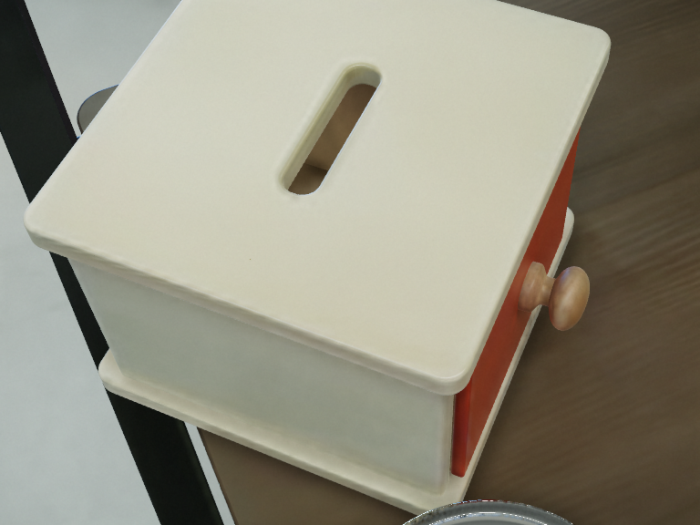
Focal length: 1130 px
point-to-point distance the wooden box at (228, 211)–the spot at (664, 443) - 7.4 inches.
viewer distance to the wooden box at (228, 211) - 13.8 inches.
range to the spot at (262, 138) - 14.5 inches.
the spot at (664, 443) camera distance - 16.5 inches.
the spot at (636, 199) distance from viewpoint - 19.1 inches.
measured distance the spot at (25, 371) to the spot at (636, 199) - 36.8 inches.
